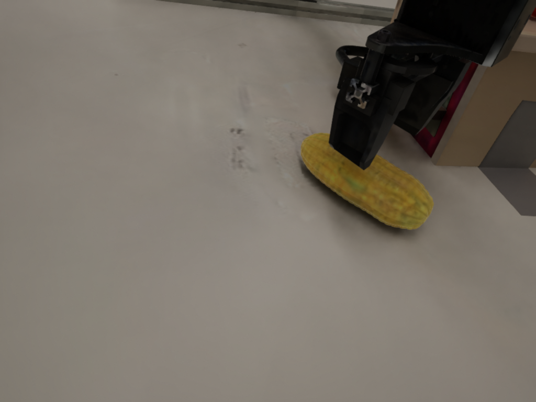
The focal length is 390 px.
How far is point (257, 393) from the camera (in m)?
0.156
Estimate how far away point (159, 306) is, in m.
0.178
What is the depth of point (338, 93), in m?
0.186
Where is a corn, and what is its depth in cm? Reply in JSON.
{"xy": [382, 200], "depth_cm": 22.7}
